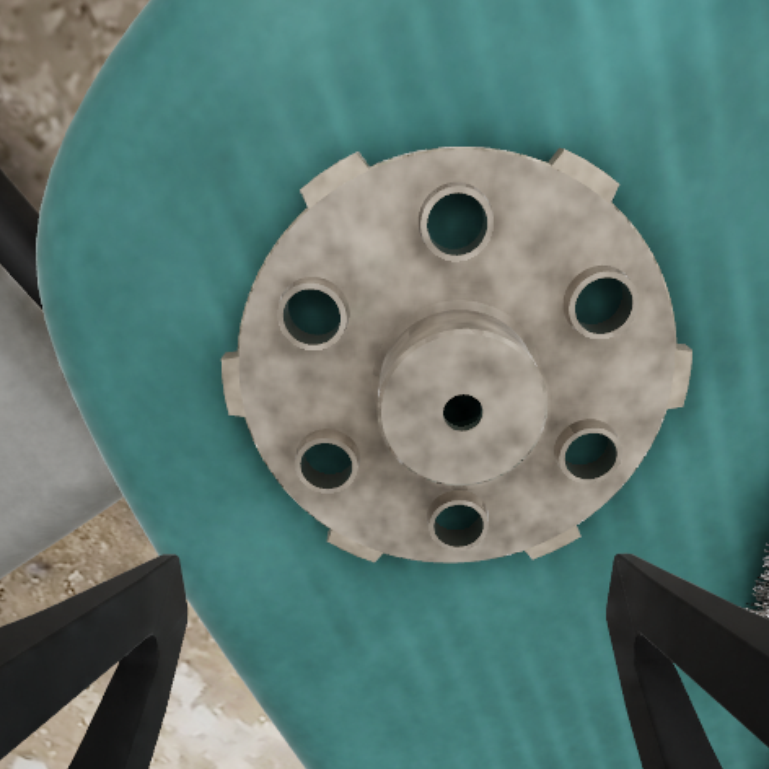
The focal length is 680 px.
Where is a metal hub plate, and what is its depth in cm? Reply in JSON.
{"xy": [525, 284], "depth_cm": 17.8}
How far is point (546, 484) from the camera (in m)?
0.203
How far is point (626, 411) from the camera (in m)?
0.193
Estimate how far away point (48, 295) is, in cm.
19.1
